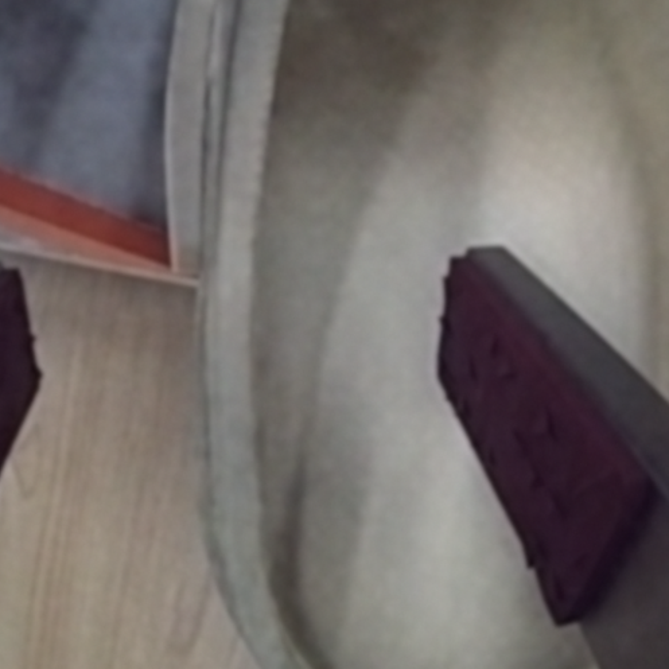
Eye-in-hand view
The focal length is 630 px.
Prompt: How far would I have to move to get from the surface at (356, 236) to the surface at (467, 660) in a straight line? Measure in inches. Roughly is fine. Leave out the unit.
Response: 3

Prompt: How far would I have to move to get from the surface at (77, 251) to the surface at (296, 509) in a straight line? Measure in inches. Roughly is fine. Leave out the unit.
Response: 3

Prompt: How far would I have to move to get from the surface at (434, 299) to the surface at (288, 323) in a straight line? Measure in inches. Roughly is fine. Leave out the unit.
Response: 1

